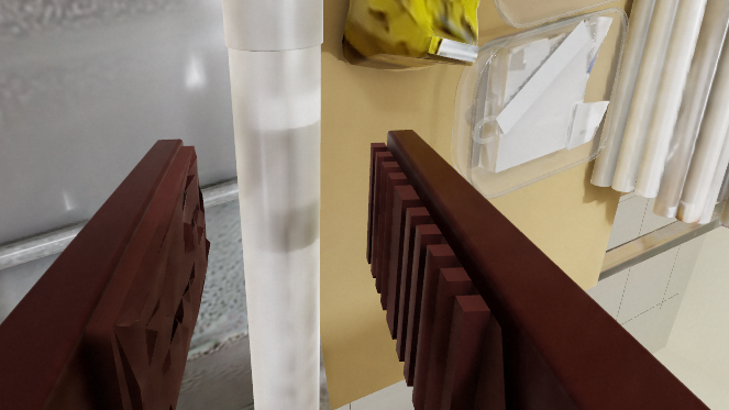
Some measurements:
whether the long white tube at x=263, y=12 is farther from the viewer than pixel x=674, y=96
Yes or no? no
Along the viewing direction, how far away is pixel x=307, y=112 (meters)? The camera is 0.079 m from pixel x=307, y=112.
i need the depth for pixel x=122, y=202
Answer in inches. 2.0 in or so.
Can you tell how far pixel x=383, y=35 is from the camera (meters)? Roughly 0.241 m from the viewpoint.
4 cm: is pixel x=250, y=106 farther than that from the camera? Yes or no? yes
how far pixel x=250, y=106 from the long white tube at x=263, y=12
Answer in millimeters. It comes to 14 mm.
